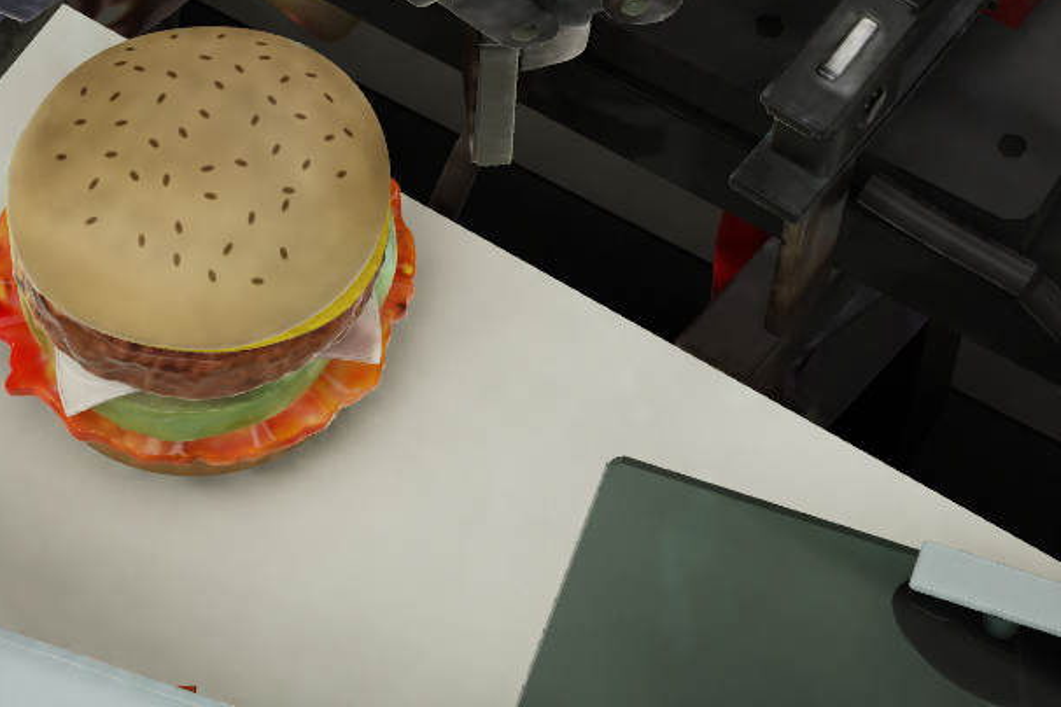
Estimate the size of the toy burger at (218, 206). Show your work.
True size ≈ 8.1 cm
Opposite edges: (140, 468), (270, 33)
Apparent size = sqrt((270 - 140)^2 + (468 - 33)^2) = 454 px
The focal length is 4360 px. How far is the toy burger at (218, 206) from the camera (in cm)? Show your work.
Distance from the camera = focal length * true size / apparent size = 4360 * 8.1 / 454 = 77.8 cm
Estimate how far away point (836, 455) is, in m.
0.806
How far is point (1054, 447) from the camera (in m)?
1.644
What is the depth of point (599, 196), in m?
1.746
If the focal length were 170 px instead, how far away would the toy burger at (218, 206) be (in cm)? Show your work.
Distance from the camera = focal length * true size / apparent size = 170 * 8.1 / 454 = 3.0 cm
